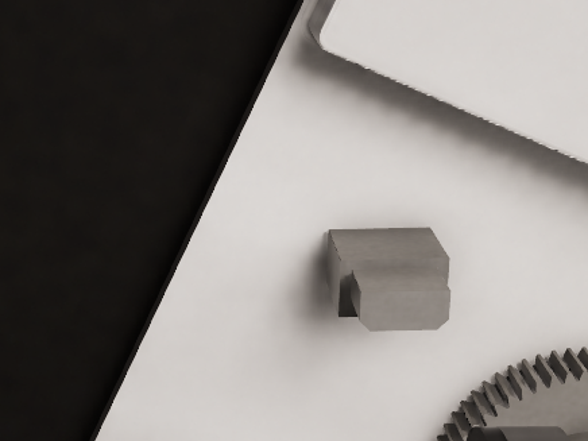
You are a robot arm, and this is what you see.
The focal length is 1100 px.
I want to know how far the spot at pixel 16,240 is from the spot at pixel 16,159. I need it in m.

about 0.018 meters

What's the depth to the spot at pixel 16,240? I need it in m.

about 0.228 meters

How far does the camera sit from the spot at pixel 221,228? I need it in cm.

about 22.5 centimeters

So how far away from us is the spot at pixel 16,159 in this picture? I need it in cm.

about 22.1 centimeters

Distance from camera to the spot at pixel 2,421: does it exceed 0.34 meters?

nope

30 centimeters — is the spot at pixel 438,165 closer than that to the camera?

yep

